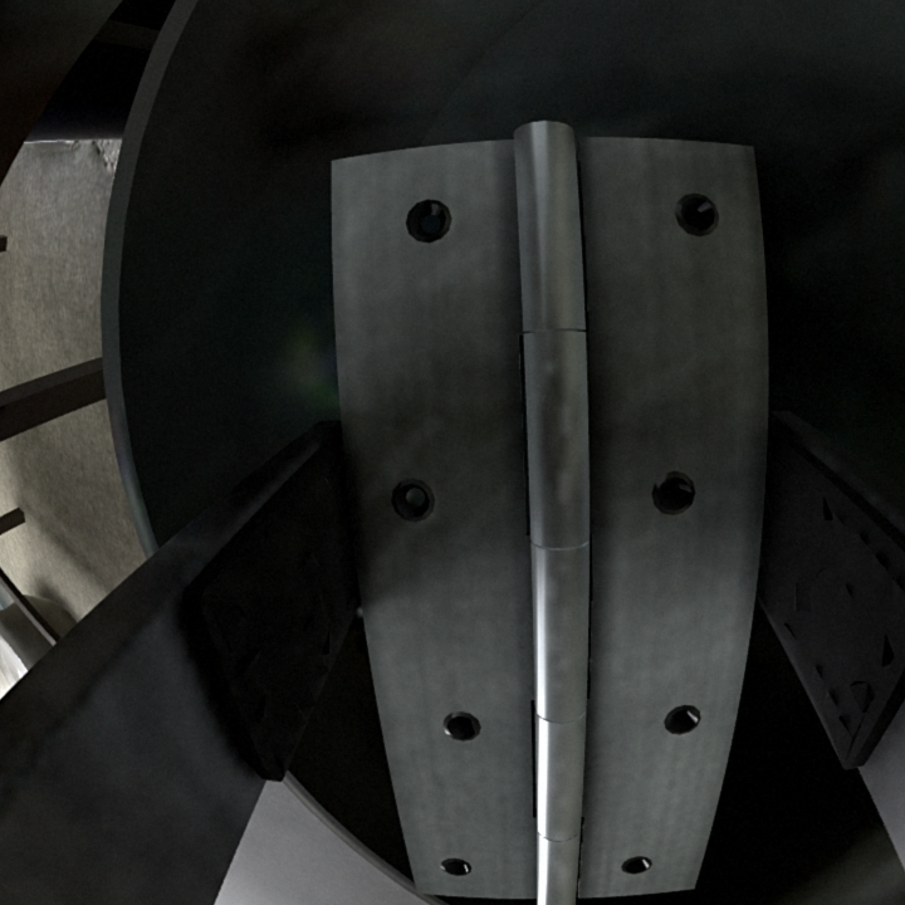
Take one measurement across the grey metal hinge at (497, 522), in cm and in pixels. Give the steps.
True size ≈ 5.6 cm
Edge pixels: (352, 529), (764, 511)
Apparent size = √((764 - 352)² + (529 - 511)²) = 412 px
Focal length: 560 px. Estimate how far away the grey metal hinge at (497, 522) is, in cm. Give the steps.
Depth = focal length · true size / apparent size = 560 · 5.6 / 412 = 7.6 cm
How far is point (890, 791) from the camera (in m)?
0.038
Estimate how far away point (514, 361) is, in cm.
6.7
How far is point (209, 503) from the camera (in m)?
0.118
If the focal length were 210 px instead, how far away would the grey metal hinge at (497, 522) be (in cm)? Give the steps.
Depth = focal length · true size / apparent size = 210 · 5.6 / 412 = 2.9 cm
